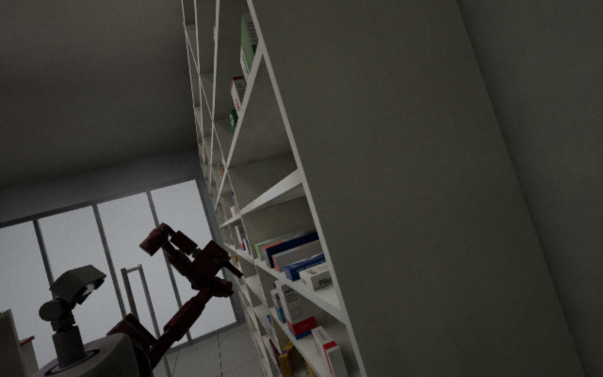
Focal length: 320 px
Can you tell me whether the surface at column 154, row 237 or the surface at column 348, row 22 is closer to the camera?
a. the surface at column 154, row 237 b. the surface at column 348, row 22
b

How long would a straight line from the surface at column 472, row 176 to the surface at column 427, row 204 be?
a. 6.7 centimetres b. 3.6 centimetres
a

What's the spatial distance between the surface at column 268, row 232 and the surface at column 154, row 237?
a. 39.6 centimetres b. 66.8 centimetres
a

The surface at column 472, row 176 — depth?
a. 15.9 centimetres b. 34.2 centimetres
b

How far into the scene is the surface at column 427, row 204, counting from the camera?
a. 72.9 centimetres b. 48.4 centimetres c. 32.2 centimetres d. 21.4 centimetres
c

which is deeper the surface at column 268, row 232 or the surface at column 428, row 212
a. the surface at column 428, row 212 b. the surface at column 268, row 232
b

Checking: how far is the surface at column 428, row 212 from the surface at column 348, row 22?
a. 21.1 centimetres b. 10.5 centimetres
a

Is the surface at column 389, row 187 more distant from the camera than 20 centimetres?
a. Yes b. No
a

